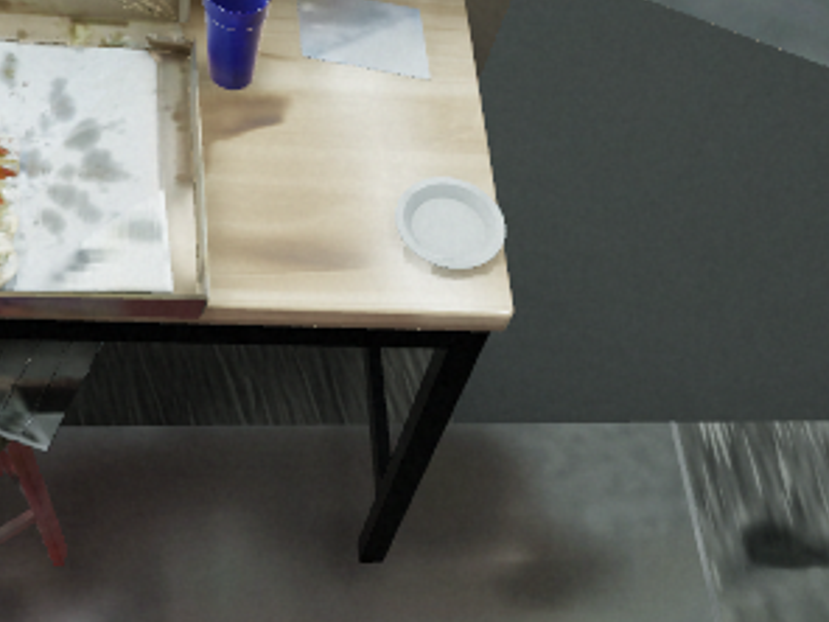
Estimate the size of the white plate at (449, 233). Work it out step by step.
True span ≈ 15.2 cm
Edge pixels: (395, 222), (503, 222)
Apparent span = 503 − 395 = 108 px
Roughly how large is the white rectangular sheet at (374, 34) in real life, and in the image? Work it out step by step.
True span ≈ 18.8 cm
Edge pixels: (300, 20), (425, 45)
Apparent span = √((425 − 300)² + (45 − 20)²) = 127 px
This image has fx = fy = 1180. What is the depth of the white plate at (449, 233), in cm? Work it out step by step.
Depth = focal length × true span / apparent span = 1180 × 15.2 / 108 = 166.1 cm
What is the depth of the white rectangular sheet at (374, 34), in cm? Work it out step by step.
Depth = focal length × true span / apparent span = 1180 × 18.8 / 127 = 174.7 cm
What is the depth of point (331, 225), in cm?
159.3
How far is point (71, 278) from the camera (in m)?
1.472
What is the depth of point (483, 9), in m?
1.877
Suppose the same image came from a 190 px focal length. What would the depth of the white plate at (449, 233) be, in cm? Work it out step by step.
Depth = focal length × true span / apparent span = 190 × 15.2 / 108 = 26.7 cm
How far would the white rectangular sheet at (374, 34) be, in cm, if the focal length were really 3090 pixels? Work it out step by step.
Depth = focal length × true span / apparent span = 3090 × 18.8 / 127 = 457.4 cm
